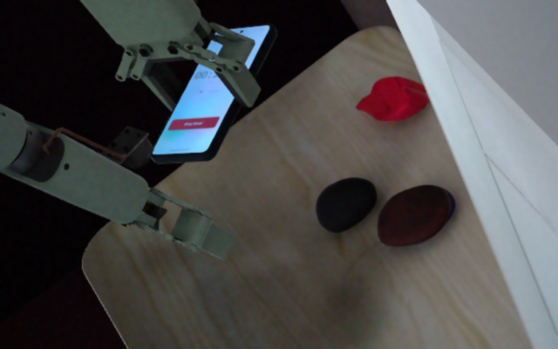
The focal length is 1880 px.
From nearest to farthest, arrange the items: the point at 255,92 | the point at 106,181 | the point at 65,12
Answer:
the point at 106,181 → the point at 255,92 → the point at 65,12

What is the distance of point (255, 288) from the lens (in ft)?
5.894

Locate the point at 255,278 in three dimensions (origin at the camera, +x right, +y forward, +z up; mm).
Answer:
(-23, 1807, -100)

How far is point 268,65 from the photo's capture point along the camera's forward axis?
123.32 inches

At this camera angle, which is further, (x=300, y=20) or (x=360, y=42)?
(x=300, y=20)

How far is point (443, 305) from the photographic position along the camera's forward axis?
1.648 metres

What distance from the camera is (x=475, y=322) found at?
1.613 meters

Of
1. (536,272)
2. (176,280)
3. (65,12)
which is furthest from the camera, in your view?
(65,12)

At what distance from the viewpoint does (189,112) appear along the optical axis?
5.729 feet

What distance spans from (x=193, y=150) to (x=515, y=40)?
0.641 m

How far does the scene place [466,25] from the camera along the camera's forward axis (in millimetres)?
1131

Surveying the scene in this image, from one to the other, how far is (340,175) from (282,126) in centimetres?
13.1

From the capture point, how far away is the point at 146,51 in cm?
170.4

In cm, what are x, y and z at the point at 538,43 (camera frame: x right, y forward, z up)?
(15.1, 109.4, 7.6)

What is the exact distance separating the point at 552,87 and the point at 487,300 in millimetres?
591

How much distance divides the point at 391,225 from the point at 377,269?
42mm

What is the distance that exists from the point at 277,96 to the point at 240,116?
1169 millimetres

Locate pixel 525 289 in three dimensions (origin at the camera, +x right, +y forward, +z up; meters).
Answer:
(0.179, 1.362, -0.083)

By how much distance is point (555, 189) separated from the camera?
3.520 feet

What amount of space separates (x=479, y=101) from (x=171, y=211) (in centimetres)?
84.4

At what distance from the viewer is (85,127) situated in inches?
121.13

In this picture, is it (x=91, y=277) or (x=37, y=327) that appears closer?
(x=91, y=277)

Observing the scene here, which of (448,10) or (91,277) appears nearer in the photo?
(448,10)
